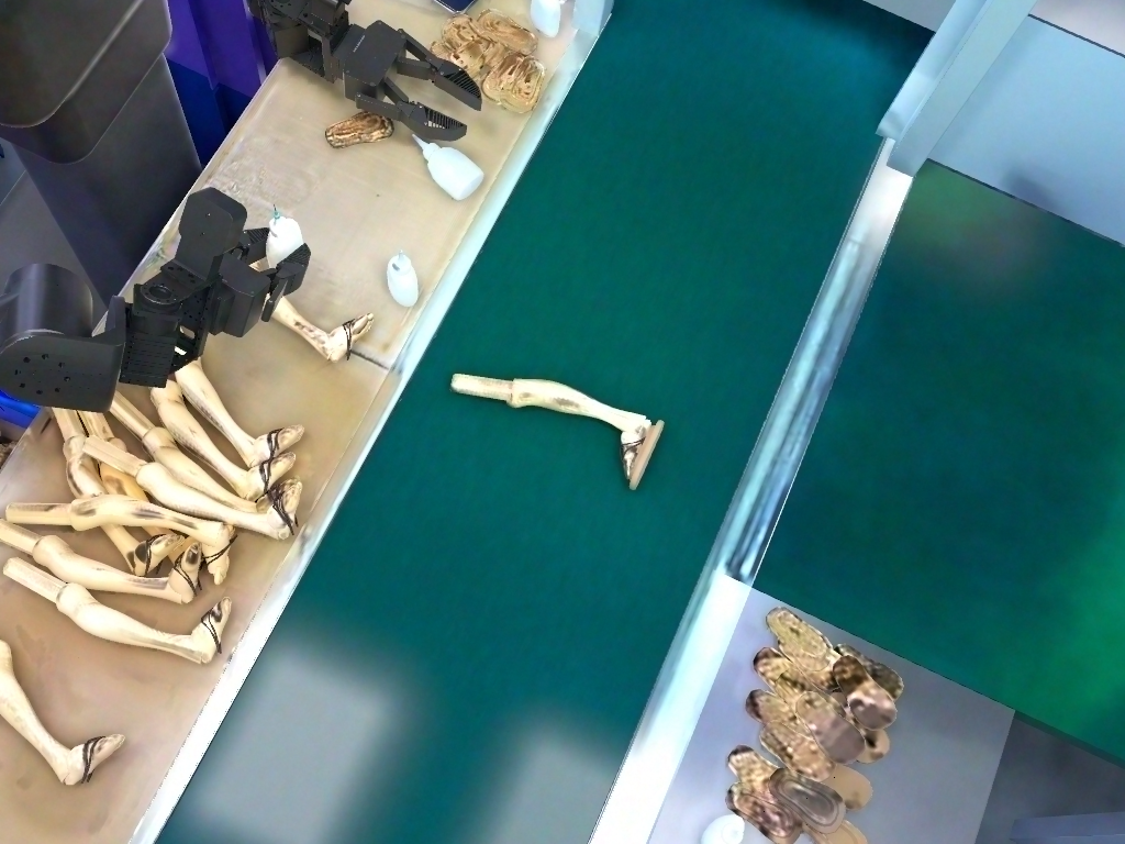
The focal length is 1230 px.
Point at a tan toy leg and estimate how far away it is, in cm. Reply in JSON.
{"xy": [334, 347], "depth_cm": 139.5}
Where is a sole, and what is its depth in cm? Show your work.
Position in the image: (520, 37)
Endpoints: (481, 14), (533, 50)
Size in pixels = √((533 - 481)² + (50 - 14)²) = 63 px
Actual size ≈ 8.4 cm
Distance from the camera = focal length · actual size / size in pixels = 1230 · 8.4 / 63 = 164.0 cm
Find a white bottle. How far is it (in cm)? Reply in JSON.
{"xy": [407, 289], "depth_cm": 139.9}
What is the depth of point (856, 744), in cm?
127.9
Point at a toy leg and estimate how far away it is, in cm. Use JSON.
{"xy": [219, 548], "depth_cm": 128.0}
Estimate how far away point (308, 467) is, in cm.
136.6
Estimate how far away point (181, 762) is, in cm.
124.7
